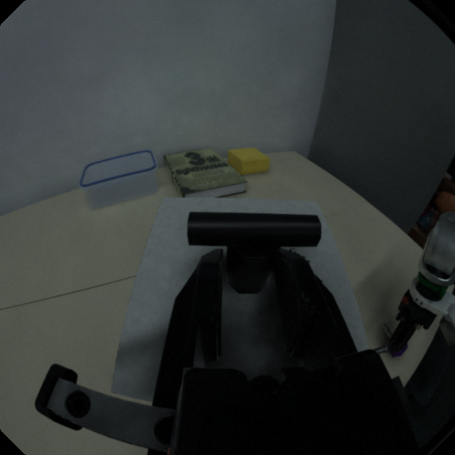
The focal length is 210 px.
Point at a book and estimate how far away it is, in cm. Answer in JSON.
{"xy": [204, 181], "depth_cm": 50.1}
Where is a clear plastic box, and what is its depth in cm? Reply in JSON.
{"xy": [118, 167], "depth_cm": 47.0}
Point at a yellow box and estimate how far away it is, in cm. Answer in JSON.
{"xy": [246, 166], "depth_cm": 58.8}
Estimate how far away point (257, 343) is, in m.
0.082
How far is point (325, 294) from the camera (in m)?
0.067
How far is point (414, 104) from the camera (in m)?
0.452
